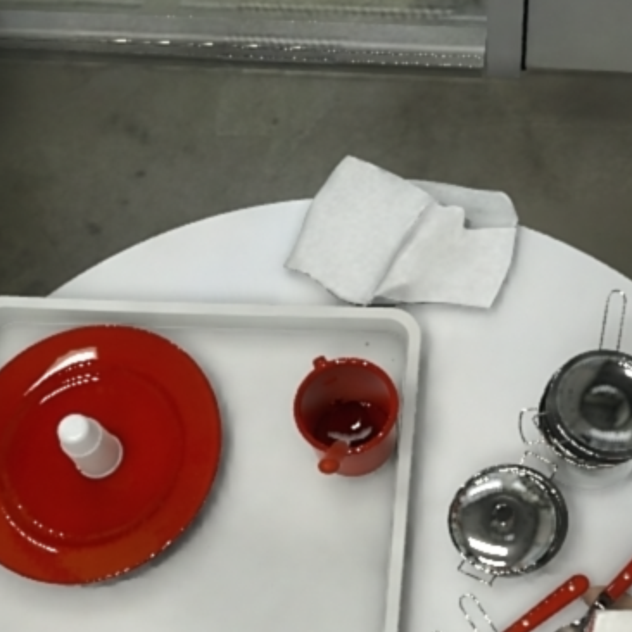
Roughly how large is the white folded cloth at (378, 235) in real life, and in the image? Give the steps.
True size ~ 21.2 cm
Opposite edges: (303, 218), (509, 267)
Size in pixels = sqrt((509 - 303)**2 + (267 - 218)**2) = 212 px
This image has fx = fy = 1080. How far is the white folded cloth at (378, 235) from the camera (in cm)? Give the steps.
Distance = focal length * true size / size in pixels = 1080 * 21.2 / 212 = 108.0 cm
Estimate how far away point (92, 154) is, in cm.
209.2
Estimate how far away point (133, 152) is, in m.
2.08
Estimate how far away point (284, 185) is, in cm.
201.8
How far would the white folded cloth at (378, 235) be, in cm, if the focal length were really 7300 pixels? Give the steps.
Distance = focal length * true size / size in pixels = 7300 * 21.2 / 212 = 730.0 cm
